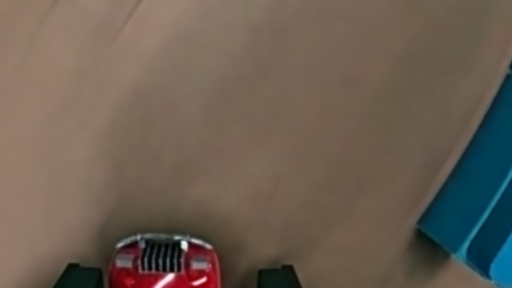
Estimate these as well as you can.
Prompt: Does the direction the gripper faces take it within 0.8 cm of the spot at (219,257)?
(A) No
(B) Yes
Response: (A) No

Prompt: How far does the spot at (233,235) sit from the gripper fingertips, in cm?
Response: 3.1 cm

Prompt: How far is the spot at (366,265) laterally from where the fingertips are?
(A) 9.3 cm right
(B) 9.3 cm left
Response: (A) 9.3 cm right

Prompt: Along the line the hand is pointing, how far ahead of the fingertips does the spot at (366,265) lie, in cm?
Response: 0.7 cm

Prompt: what depth is the spot at (219,257) at
(A) 17.5 cm
(B) 3.7 cm
(C) 1.7 cm
(D) 8.1 cm
Response: (A) 17.5 cm

